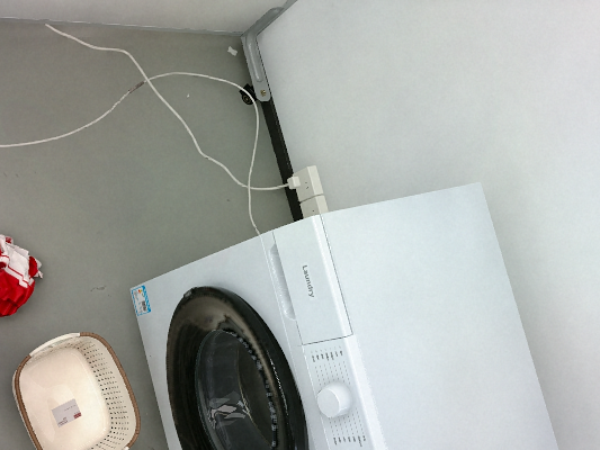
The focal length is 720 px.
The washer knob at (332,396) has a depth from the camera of 1.1 m.
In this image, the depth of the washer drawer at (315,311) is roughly 1.2 m.
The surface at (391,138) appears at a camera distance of 1.8 m.
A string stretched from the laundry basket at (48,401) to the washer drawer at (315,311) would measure 0.8 m.
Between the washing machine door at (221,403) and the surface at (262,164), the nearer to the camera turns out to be the washing machine door at (221,403).
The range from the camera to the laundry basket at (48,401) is 1.7 m.
